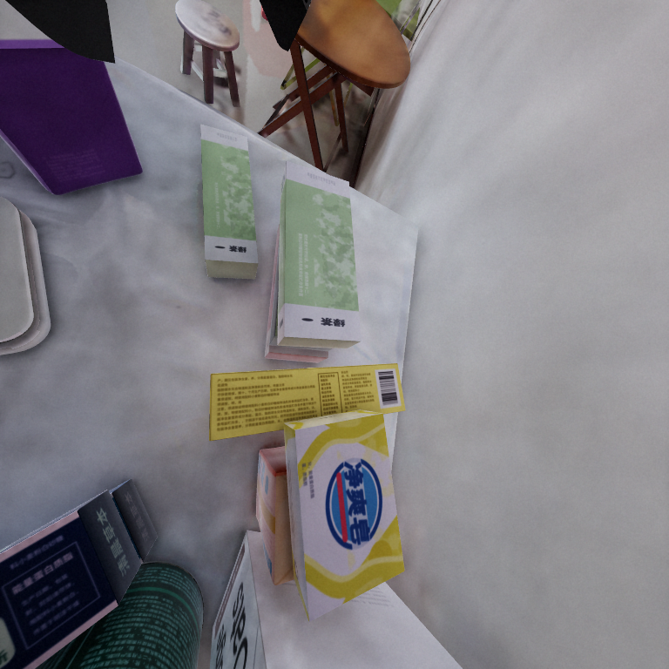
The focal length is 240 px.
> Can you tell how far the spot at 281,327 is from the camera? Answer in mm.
206 mm
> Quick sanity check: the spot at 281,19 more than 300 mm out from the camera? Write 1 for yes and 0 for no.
0
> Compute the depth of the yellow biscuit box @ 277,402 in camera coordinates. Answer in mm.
171 mm
